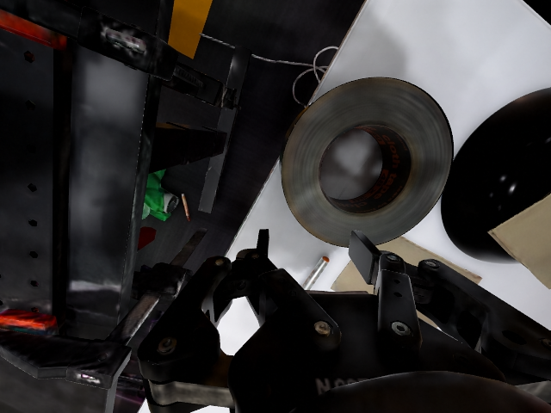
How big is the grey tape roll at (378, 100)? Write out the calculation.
Real span ≈ 14.7 cm
Edges: (286, 202), (448, 121)
Span in pixels = √((448 - 286)² + (202 - 121)²) = 181 px
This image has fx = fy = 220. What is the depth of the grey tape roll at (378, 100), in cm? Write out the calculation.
Distance from the camera = focal length · real span / span in pixels = 220 · 14.7 / 181 = 17.9 cm
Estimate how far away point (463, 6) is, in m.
0.192
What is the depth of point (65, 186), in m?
0.148
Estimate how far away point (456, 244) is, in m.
0.259
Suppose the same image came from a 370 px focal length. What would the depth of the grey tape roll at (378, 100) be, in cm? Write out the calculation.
Distance from the camera = focal length · real span / span in pixels = 370 · 14.7 / 181 = 30.0 cm
